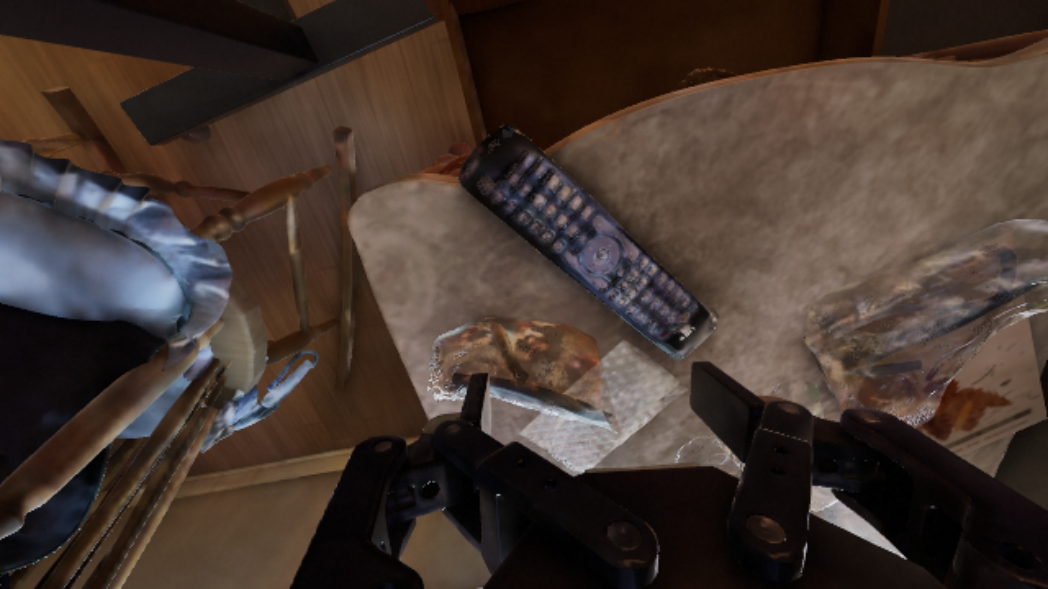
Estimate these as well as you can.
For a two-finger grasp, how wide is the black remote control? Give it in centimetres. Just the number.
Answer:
5
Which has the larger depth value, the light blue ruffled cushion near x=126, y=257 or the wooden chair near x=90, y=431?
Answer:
light blue ruffled cushion
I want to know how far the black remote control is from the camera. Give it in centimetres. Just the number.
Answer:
26
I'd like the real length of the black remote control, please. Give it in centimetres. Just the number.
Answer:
21
